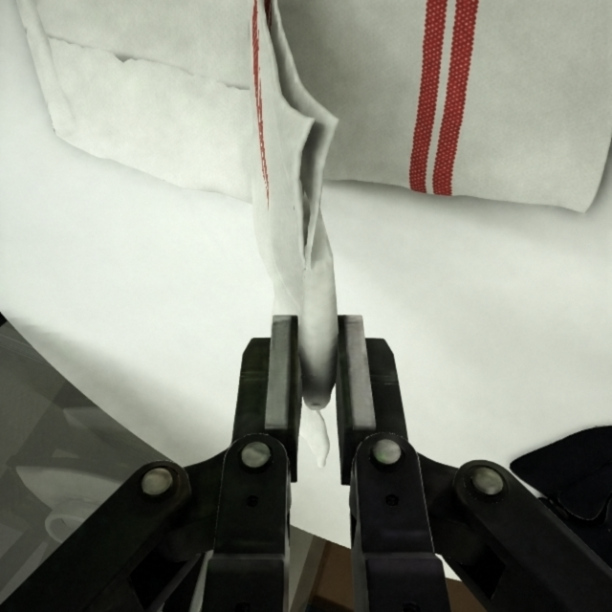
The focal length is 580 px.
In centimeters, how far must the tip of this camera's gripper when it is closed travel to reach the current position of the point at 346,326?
1.5

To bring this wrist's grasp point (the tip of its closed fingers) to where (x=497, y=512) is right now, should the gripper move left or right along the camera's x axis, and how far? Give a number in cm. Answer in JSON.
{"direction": "right", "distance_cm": 3.1}

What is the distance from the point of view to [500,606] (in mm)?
108

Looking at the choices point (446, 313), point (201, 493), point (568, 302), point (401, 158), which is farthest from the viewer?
point (446, 313)

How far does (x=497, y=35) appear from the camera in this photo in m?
0.27

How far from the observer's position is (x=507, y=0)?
25.6cm

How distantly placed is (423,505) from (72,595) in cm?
6.1

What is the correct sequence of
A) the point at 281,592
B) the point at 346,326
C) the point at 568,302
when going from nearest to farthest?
1. the point at 281,592
2. the point at 346,326
3. the point at 568,302

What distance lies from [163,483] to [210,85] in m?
0.23

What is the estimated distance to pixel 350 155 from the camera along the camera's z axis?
32.9cm

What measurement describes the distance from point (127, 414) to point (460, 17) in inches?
19.79

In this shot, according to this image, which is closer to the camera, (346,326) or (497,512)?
(497,512)

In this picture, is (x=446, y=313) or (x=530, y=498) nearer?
(x=530, y=498)

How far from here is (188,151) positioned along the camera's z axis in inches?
12.60

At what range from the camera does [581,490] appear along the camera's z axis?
0.46m

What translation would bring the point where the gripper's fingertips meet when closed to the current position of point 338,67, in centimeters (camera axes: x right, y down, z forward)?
(1.3, -13.2, 14.3)

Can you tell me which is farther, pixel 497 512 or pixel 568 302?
pixel 568 302

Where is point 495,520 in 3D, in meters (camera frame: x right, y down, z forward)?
(0.034, 0.038, 0.102)

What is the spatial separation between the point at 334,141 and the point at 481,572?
25.7 cm

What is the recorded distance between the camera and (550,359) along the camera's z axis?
392 mm

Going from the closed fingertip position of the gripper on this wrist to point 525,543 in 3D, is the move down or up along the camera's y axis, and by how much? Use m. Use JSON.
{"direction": "down", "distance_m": 0.032}

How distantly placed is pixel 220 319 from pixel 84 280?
0.403ft

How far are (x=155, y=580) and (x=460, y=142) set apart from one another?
261 millimetres

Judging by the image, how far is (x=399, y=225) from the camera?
0.36 m

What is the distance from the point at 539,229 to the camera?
0.33 metres

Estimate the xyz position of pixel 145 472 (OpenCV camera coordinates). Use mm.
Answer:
(-30, 32, 110)

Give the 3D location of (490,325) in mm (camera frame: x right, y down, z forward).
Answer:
(124, 13, 388)
